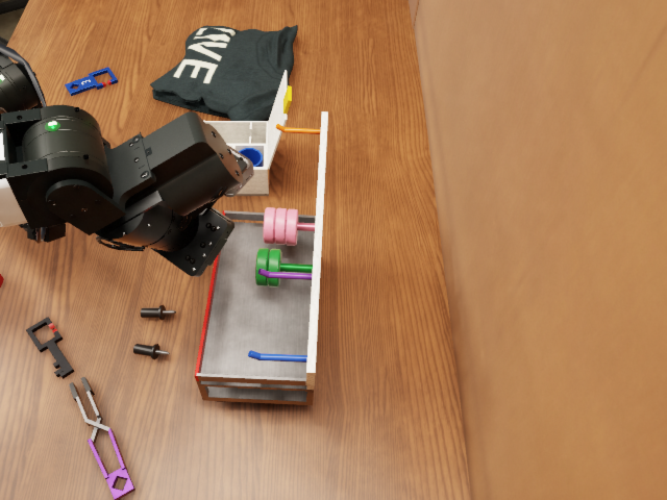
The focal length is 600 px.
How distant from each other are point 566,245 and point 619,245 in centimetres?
8.2

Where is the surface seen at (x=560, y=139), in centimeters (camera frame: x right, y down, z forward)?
(19.0, -9.3, 50.1)

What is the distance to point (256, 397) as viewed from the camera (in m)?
0.73

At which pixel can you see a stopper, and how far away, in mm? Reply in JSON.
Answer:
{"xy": [156, 351], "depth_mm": 789}

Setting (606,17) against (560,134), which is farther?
(560,134)

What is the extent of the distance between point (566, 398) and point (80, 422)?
577 millimetres

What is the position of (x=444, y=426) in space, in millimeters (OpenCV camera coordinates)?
(142, 226, 765)

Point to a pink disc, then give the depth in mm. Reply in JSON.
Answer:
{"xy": [268, 234], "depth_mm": 753}

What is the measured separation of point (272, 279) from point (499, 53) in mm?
368

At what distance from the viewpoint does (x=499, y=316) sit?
2.093 feet

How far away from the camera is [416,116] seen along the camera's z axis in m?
1.09

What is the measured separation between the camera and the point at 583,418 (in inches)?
17.31

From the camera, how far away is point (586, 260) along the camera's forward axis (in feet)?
1.46

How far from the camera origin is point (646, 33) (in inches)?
14.85

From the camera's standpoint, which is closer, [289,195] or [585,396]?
[585,396]

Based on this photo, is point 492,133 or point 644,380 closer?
point 644,380

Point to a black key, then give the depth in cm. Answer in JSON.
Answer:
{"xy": [65, 365], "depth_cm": 77.8}

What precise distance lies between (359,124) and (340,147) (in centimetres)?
6.8

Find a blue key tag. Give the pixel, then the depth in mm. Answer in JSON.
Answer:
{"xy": [87, 84], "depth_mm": 1085}

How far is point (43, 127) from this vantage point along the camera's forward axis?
0.43 metres

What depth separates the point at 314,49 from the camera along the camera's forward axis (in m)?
1.19
